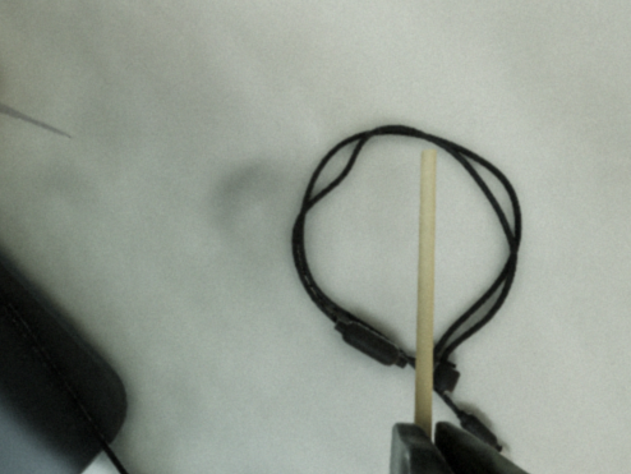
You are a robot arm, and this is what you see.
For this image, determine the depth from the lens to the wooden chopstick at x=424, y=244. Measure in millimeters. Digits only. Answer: 110
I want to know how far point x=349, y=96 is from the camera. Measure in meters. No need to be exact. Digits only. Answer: 0.24
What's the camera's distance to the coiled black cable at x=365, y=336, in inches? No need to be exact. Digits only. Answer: 8
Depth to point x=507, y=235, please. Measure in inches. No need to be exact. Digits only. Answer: 9
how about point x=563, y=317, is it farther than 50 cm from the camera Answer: No.
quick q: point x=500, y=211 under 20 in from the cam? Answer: Yes.
